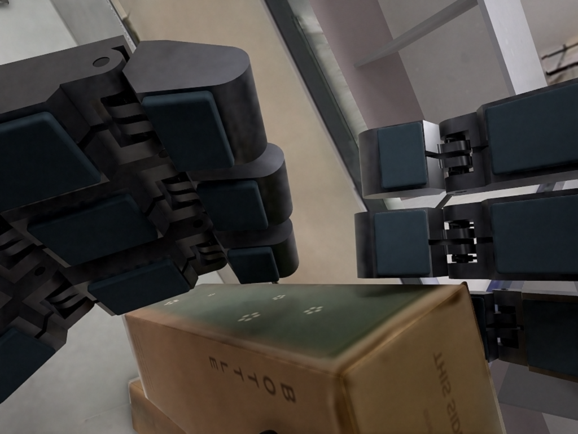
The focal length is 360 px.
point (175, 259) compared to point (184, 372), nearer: point (175, 259)
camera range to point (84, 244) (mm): 113
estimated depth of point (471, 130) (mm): 125
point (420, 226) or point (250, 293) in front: point (420, 226)
